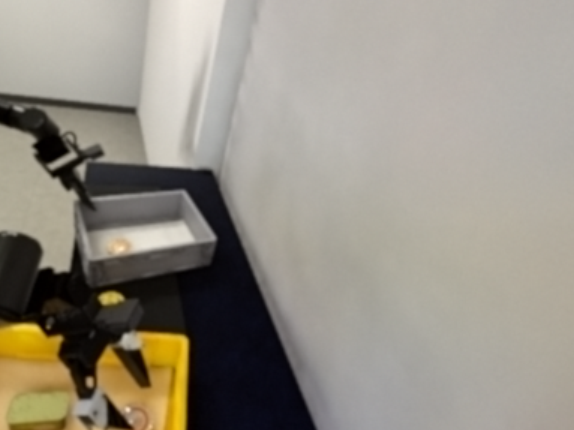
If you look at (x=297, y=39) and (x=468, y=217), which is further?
(x=297, y=39)

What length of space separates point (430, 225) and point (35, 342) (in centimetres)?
84.8

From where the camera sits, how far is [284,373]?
991 millimetres

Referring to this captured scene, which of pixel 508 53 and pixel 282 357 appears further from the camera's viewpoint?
pixel 282 357

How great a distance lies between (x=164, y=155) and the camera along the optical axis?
2.431 metres

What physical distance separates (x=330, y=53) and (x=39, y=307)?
852mm

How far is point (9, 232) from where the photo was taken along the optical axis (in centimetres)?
47.3

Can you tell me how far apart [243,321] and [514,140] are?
31.65 inches

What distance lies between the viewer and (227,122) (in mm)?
1654

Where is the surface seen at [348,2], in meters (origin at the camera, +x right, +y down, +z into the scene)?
(0.138, -0.510, 0.881)

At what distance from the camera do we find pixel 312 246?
1.026 m

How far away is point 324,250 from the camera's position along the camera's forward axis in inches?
38.40

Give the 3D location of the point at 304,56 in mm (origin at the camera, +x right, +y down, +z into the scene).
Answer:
(42, -462, 1059)

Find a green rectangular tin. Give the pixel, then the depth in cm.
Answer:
[32, 405], 67.5 cm

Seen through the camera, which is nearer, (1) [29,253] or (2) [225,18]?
(1) [29,253]

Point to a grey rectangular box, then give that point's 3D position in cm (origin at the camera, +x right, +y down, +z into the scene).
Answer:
[119,209], at (-59.7, -2.2, 121.5)

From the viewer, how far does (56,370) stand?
2.578ft

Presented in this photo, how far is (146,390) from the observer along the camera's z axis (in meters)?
0.824

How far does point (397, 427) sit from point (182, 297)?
0.632m
